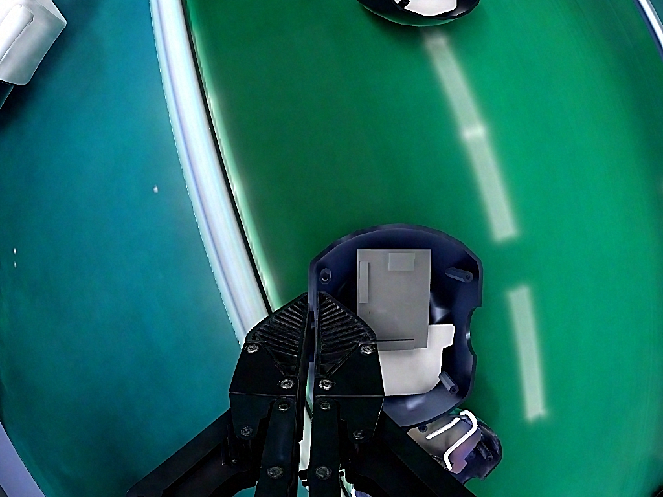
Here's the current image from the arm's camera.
1. Estimate the camera's range to the point at (74, 50).
[1] 2 centimetres [2] 10 centimetres [3] 5 centimetres [4] 21 centimetres
4
2. Give me the range from the camera to the point at (0, 133).
[1] 22 centimetres [2] 12 centimetres [3] 76 centimetres [4] 41 centimetres
1
3. Say the depth of the point at (605, 395).
[1] 15 centimetres [2] 25 centimetres [3] 9 centimetres
2
4. Looking at this photo, what's the depth of the point at (180, 199)?
[1] 49 centimetres [2] 22 centimetres
2
5. How much further away from here is the point at (334, 246) than the point at (332, 438)?
[1] 11 centimetres [2] 7 centimetres
2
6. Work out how far the point at (605, 395) is from the point at (74, 50).
[1] 171 centimetres [2] 102 centimetres [3] 61 centimetres [4] 287 centimetres
3
7. what is distance of the point at (289, 266) to the camera
[1] 49 centimetres [2] 5 centimetres [3] 11 centimetres [4] 23 centimetres
4
